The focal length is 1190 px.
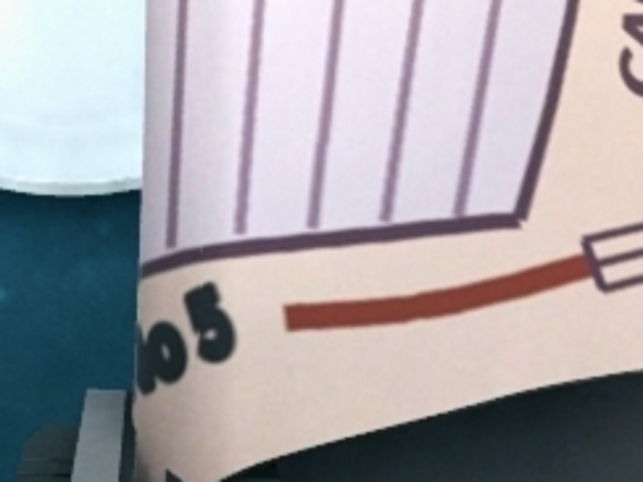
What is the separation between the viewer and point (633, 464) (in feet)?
0.610

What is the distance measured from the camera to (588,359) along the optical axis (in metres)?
0.141

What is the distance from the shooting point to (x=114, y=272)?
1.368 ft

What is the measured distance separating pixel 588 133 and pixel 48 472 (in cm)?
8.2

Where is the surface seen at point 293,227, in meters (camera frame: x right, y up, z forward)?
(-0.003, 0.002, 0.139)

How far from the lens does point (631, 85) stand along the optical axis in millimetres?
174

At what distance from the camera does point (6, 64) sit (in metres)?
0.446

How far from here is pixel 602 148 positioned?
0.163 meters

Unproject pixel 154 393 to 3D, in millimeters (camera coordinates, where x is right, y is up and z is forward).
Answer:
(-19, -18, 136)

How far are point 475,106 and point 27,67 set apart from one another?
32.6 centimetres

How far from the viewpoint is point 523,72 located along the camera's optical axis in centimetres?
16.1

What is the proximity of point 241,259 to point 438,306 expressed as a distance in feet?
0.074

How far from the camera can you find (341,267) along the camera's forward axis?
0.452ft

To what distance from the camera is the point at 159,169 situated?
151 mm

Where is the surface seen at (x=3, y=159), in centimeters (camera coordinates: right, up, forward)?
(-11.3, 2.9, 41.4)
